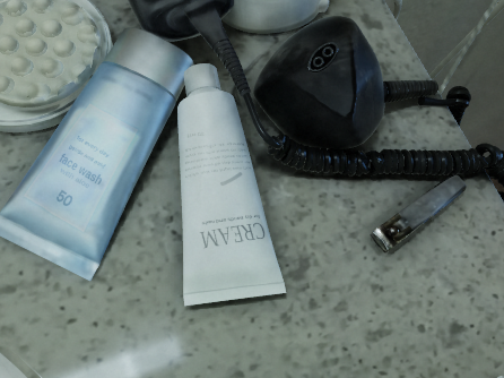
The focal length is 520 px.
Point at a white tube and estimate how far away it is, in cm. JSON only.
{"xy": [214, 224], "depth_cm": 22.9}
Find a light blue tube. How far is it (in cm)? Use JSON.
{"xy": [95, 169], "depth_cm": 23.8}
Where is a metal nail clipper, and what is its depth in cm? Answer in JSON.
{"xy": [387, 235], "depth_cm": 24.0}
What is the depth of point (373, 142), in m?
0.27
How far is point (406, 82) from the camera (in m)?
0.26
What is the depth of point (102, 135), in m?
0.24
